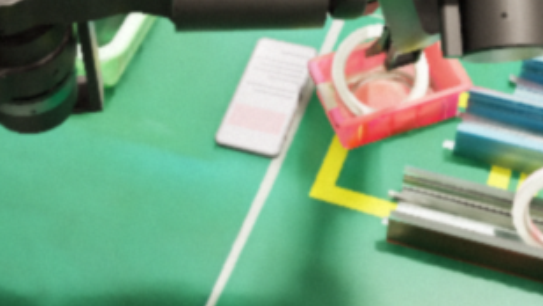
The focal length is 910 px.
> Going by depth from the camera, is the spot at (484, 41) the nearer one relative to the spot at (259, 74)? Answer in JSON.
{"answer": true}
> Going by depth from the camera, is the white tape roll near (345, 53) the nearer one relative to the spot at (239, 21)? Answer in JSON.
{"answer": false}
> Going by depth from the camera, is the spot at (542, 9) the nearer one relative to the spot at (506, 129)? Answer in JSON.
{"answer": true}
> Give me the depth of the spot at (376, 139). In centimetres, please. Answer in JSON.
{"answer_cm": 95.4}
